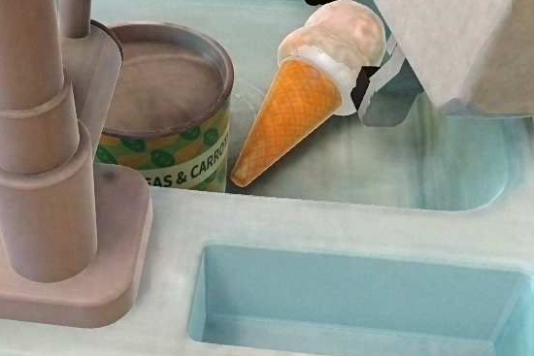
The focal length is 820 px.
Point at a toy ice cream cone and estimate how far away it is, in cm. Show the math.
Location: (318, 87)
Endpoints: (274, 162), (356, 1)
Size in the image = √((356 − 274)² + (162 − 1)²) = 181 px
Real size ≈ 7.5 cm
Depth = focal length × real size ÷ size in the image = 820 × 7.5 ÷ 181 = 34.0 cm
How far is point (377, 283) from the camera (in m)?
0.245
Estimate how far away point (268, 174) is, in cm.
33.6
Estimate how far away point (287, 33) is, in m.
0.401
